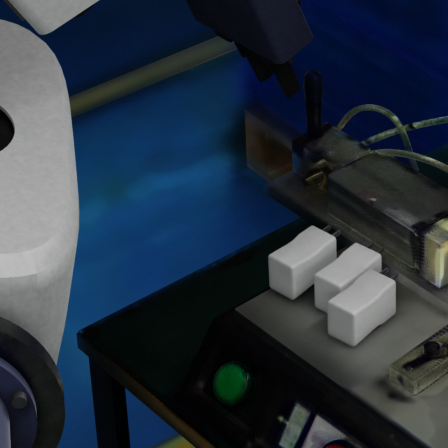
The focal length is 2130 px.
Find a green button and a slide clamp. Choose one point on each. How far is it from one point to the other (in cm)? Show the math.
Green button: pixel (230, 374), depth ≈ 199.8 cm
Slide clamp: pixel (428, 357), depth ≈ 191.5 cm
Offset across the image ≈ 17.7 cm
Depth offset = 199.8 - 191.5 = 8.3 cm
Straight-line distance = √(offset across the image² + depth offset²) = √(17.7² + 8.3²) = 19.5 cm
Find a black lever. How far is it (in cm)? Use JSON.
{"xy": [314, 106], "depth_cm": 214.5}
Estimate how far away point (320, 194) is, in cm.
214.0
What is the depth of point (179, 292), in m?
2.190
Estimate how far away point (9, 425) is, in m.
1.390
